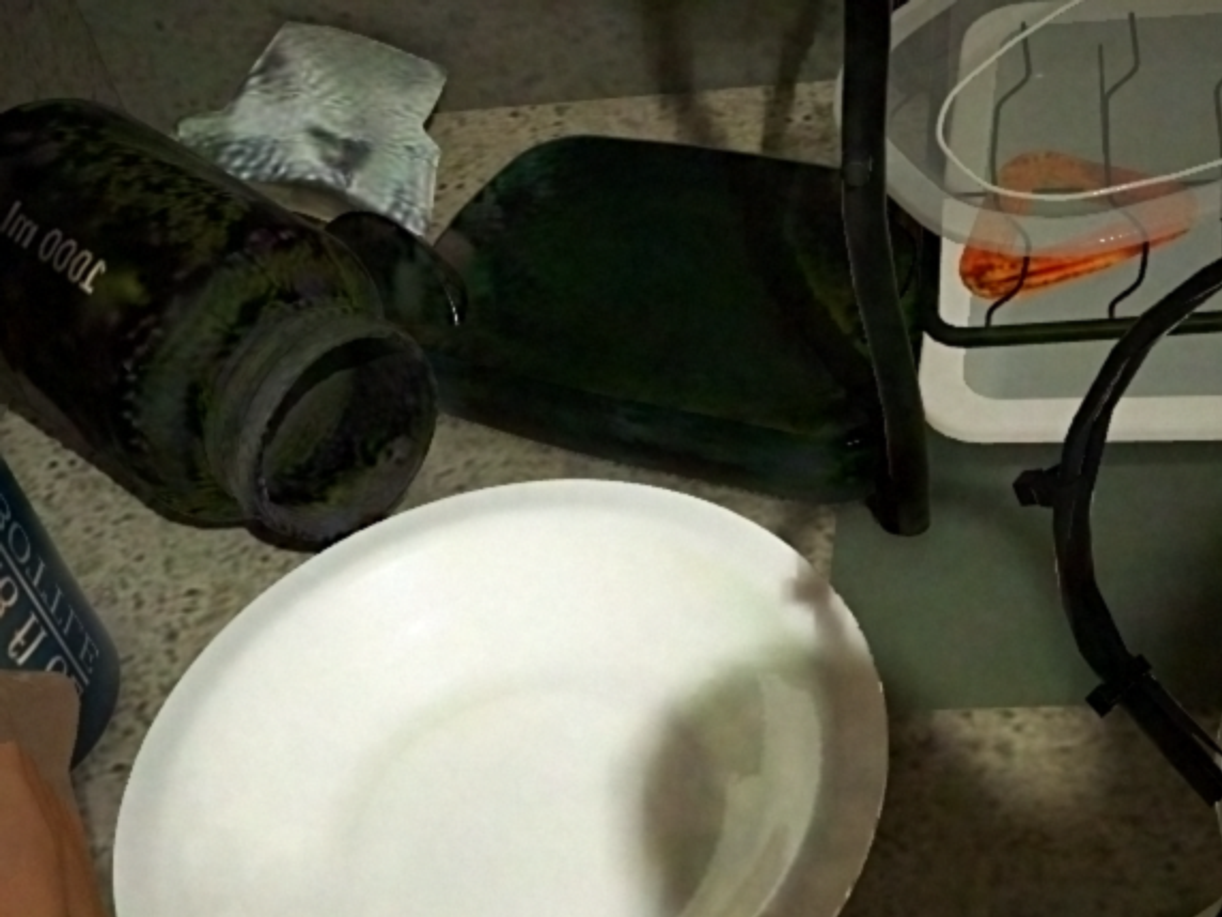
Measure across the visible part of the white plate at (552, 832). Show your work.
Physical size ≈ 22.7 cm
Edges: (139, 752), (888, 752)
Size in pixels = 888 - 139 = 749 px
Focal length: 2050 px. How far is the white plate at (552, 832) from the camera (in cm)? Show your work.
Depth = focal length * physical size / size in pixels = 2050 * 22.7 / 749 = 62.1 cm
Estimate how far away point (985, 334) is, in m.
0.62
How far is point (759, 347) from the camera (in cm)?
70.3
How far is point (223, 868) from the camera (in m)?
0.60
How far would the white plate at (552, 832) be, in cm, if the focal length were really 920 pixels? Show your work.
Depth = focal length * physical size / size in pixels = 920 * 22.7 / 749 = 27.9 cm
